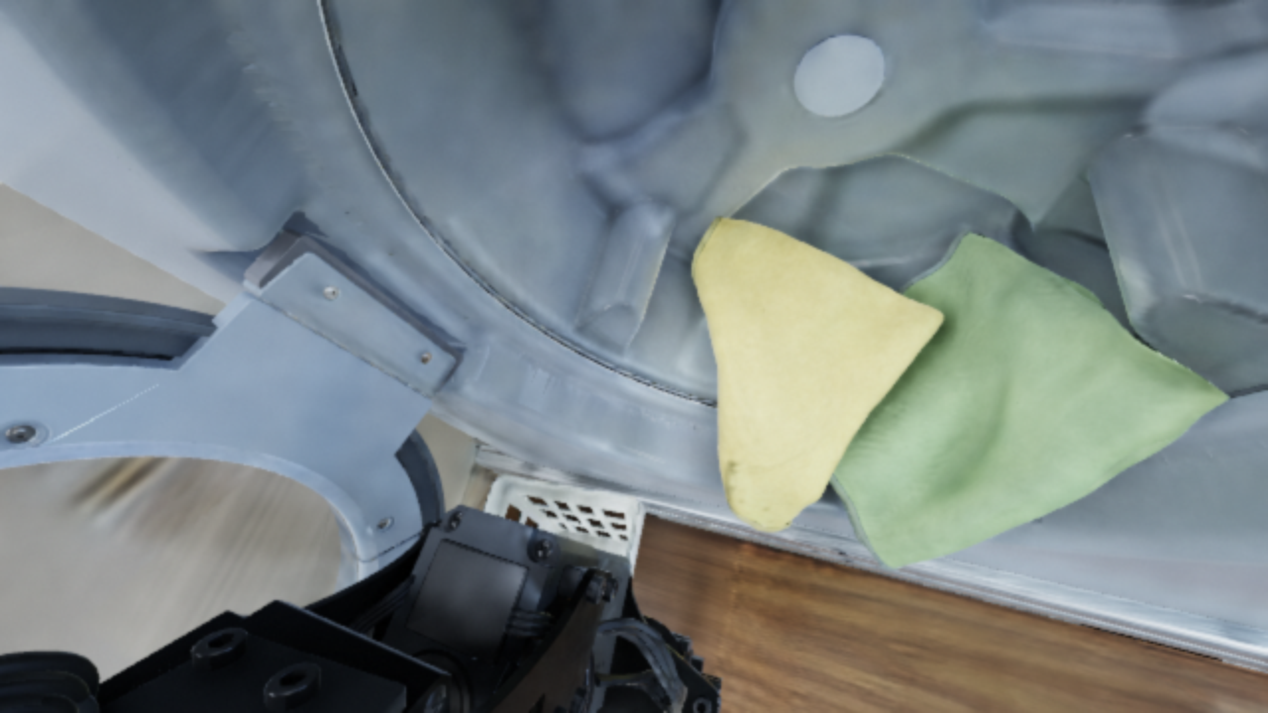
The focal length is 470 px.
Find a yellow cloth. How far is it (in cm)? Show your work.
Location: (783, 353)
Endpoints: (721, 473), (834, 257)
Apparent size = sqrt((834 - 721)^2 + (473 - 257)^2) = 244 px
True size: about 9.7 cm
Distance = focal length * true size / apparent size = 470 * 9.7 / 244 = 18.7 cm
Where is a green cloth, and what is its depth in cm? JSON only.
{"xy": [995, 434], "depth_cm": 15.7}
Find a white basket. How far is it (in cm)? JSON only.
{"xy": [498, 498], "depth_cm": 29.3}
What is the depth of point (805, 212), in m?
0.216
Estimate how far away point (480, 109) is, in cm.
15.9
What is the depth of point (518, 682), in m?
0.073
